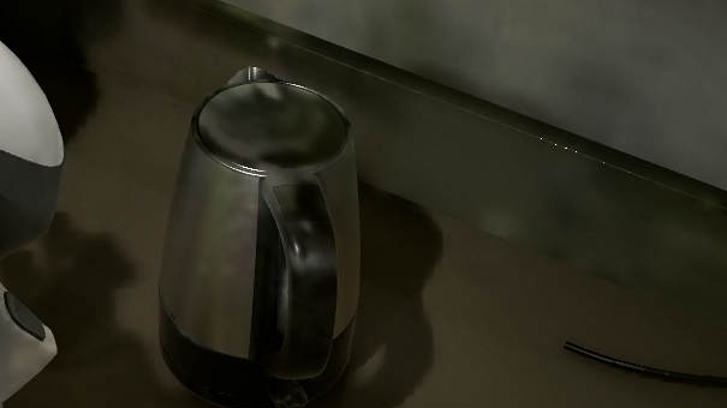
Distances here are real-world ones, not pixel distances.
How far does point (537, 59) sit from point (433, 378)?
Answer: 24.8 centimetres
need distance point (382, 39) to point (574, 259)
Answer: 23.0 centimetres
Looking at this photo, what's the depth of point (701, 133)?
Answer: 96.4 centimetres
Under 50 centimetres from the camera, point (433, 378)? (Y/N)
Answer: N
For this image, determine the depth of point (281, 48).
Answer: 106.7 centimetres
Camera distance of point (537, 59)?
Answer: 99.1 centimetres
Give me the range from the camera to point (382, 39).
Answer: 104.4 centimetres
